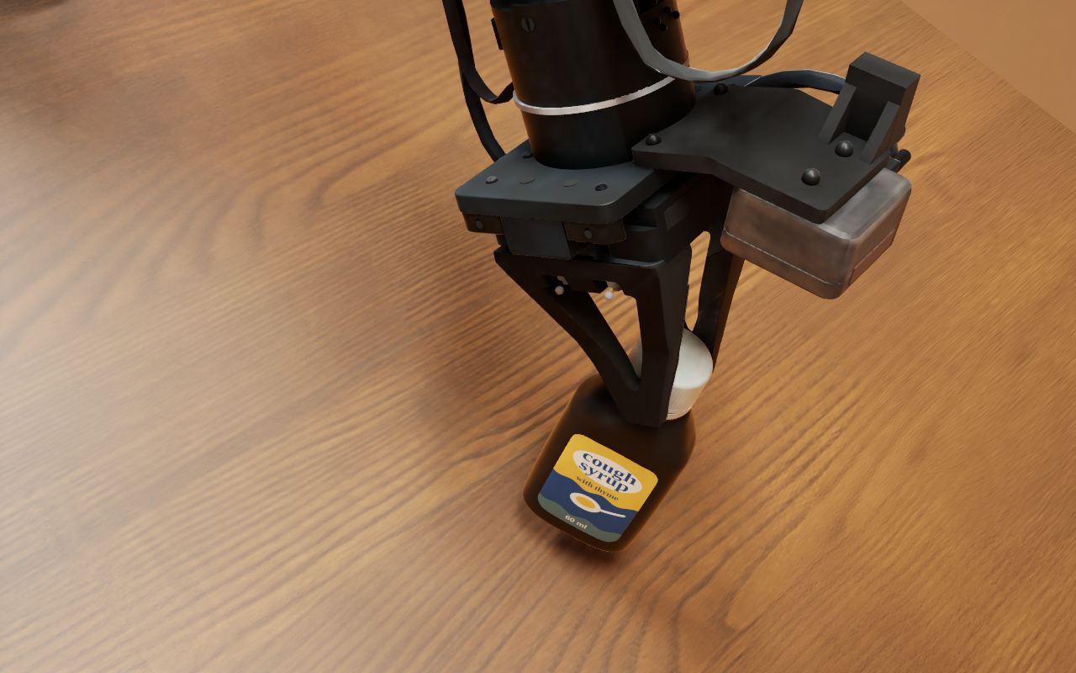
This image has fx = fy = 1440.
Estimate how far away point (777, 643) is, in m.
0.610
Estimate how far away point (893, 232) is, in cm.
43.7
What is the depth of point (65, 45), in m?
0.723
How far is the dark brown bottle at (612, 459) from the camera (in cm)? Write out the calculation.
Real size ≈ 5.0 cm
Edges: (554, 427), (669, 491)
Size in the image = √((669 − 554)² + (491 − 427)²) = 132 px
Depth = focal length × real size / size in the image = 1440 × 5.0 / 132 = 54.5 cm
